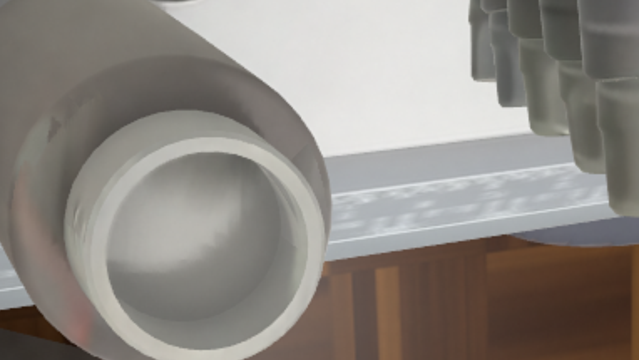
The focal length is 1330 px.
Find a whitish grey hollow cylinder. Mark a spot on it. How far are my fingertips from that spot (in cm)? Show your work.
Where the fingertips would meet: at (286, 220), depth ~ 8.0 cm
Whitish grey hollow cylinder: at (49, 106), depth ~ 24.5 cm
Ahead = object depth - fingertip depth = 24.5 - 8.0 = 16.5 cm
Right of the fingertips ~ -4.4 cm
Down from the fingertips ~ -2.0 cm
Distance = sqrt(ahead**2 + right**2 + down**2) = sqrt(16.5**2 + (-4.4)**2 + (-2.0)**2) = 17.2 cm
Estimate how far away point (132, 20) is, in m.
0.29
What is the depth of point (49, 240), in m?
0.24
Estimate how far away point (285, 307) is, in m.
0.23
